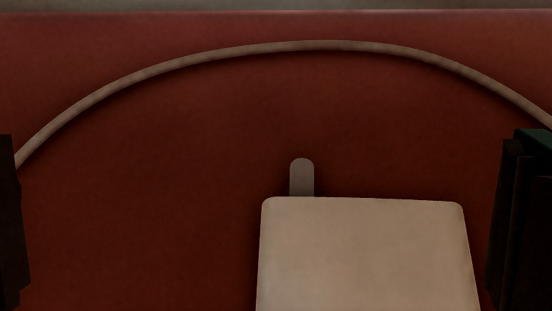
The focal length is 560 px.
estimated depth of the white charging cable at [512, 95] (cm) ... 18.4
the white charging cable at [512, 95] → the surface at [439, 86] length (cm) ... 2.3
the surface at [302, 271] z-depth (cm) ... 12.3
